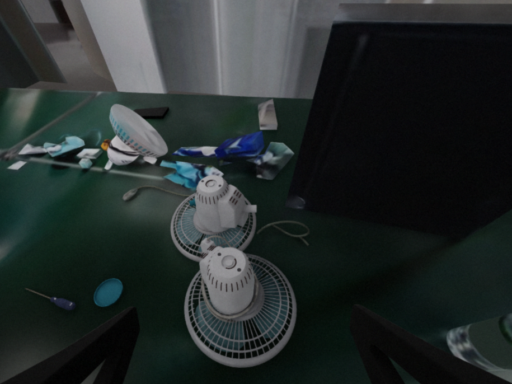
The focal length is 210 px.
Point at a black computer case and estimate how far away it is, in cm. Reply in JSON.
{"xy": [470, 79], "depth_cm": 30.9}
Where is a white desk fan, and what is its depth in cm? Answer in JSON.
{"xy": [133, 134], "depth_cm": 61.4}
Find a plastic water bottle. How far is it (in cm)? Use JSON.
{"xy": [510, 352], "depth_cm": 29.7}
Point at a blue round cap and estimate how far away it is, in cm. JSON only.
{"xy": [111, 289], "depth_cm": 46.7}
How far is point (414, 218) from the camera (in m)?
0.521
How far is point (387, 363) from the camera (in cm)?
8.0
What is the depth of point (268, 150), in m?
0.744
